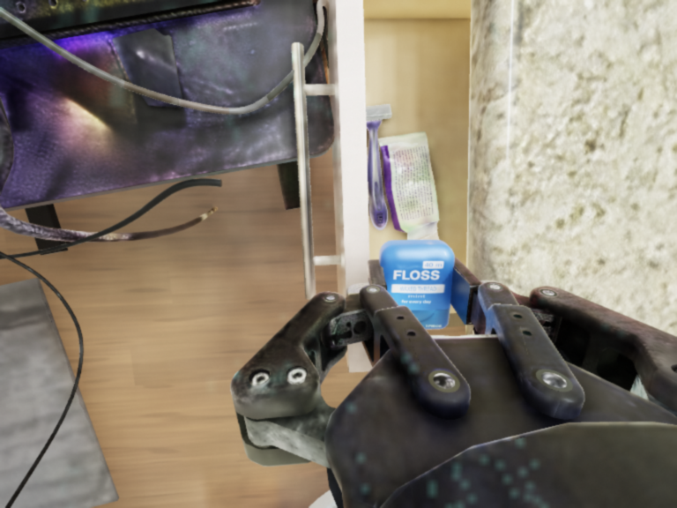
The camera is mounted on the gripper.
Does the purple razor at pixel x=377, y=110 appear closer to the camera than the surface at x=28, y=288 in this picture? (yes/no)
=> Yes
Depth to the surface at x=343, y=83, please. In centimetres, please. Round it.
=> Approx. 19 centimetres
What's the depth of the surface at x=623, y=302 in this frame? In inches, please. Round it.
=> Approx. 7 inches
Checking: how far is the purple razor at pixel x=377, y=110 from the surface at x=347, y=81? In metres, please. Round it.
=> Approx. 0.12 metres
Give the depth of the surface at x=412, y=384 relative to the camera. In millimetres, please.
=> Approx. 72 millimetres
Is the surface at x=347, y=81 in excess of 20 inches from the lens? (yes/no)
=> No
